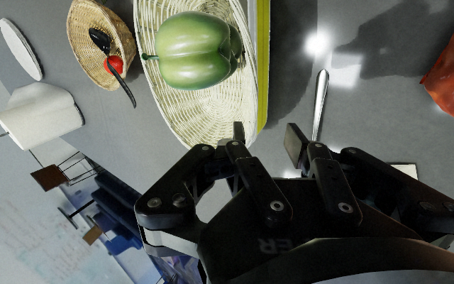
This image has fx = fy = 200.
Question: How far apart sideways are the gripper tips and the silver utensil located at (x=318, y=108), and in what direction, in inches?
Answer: 3.7 inches to the right

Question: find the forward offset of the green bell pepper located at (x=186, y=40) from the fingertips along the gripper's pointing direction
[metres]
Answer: 0.055 metres

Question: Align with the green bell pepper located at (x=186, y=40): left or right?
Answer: Left

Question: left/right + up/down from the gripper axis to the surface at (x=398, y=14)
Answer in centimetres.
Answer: 13.3 centimetres to the right / 8.9 centimetres up

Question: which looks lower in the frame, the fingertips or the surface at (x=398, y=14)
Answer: The fingertips

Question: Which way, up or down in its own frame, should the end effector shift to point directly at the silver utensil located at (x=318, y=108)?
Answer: Down

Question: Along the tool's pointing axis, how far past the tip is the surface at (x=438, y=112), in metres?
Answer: 0.045 metres

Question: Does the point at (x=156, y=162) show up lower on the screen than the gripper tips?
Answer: Yes

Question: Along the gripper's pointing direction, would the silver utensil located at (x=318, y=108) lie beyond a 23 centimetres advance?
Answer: No

